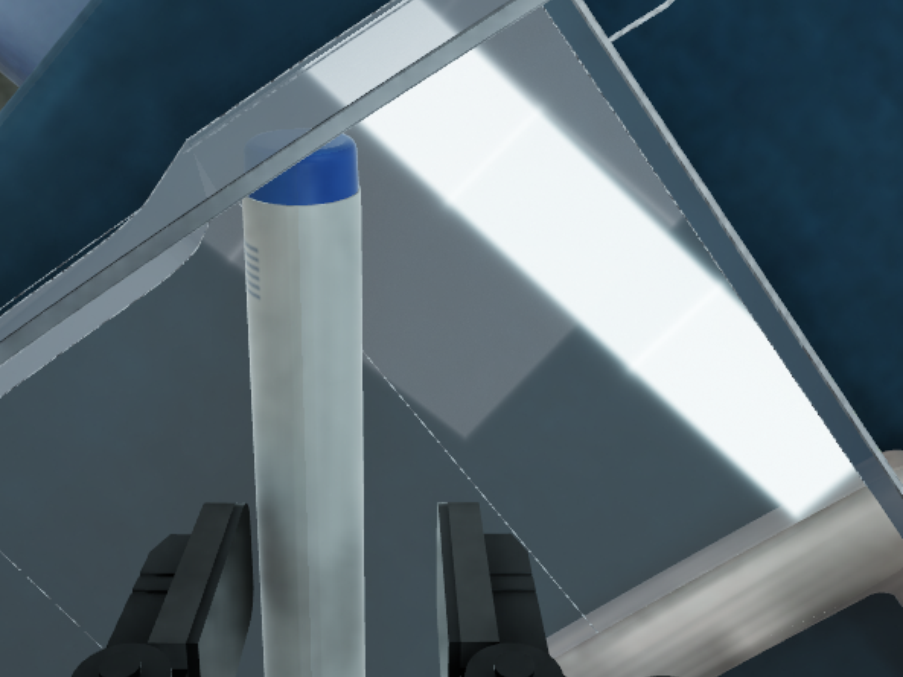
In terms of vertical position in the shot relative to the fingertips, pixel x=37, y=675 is further down.
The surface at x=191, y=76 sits 169mm from the camera.
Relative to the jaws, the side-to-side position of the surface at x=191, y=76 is 24mm to the left.
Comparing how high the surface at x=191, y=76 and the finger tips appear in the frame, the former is higher.
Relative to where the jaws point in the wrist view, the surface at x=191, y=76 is 76mm up.
